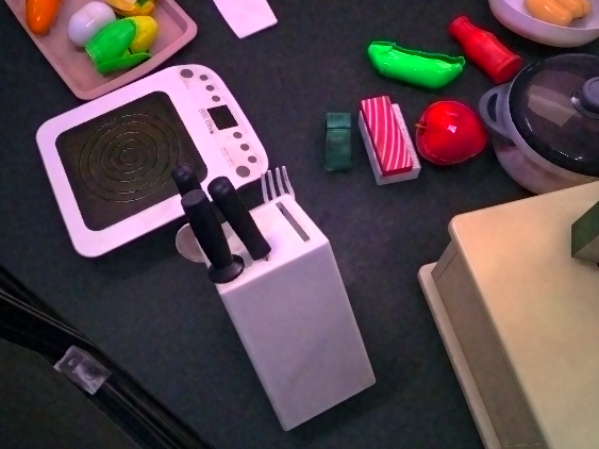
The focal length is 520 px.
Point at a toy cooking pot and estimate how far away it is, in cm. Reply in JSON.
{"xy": [514, 152], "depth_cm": 42.5}
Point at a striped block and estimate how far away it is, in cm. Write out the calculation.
Pixel: (396, 154)
Edge pixels: (371, 140), (400, 131)
Span in pixels = √((400 - 371)² + (140 - 131)²) = 30 px
True span ≈ 2.7 cm
Depth = focal length · true span / span in pixels = 520 · 2.7 / 30 = 46.8 cm
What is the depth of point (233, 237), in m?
0.330
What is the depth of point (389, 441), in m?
0.371
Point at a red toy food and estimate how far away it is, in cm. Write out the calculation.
Pixel: (452, 143)
Edge pixels: (454, 101), (454, 161)
Span in pixels = 161 - 101 = 60 px
True span ≈ 5.1 cm
Depth = focal length · true span / span in pixels = 520 · 5.1 / 60 = 44.2 cm
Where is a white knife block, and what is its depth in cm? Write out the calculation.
Pixel: (295, 333)
Edge pixels: (238, 335), (343, 285)
Span in pixels = √((343 - 238)² + (335 - 285)²) = 116 px
True span ≈ 7.1 cm
Depth = focal length · true span / span in pixels = 520 · 7.1 / 116 = 31.8 cm
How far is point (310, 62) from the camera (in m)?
0.535
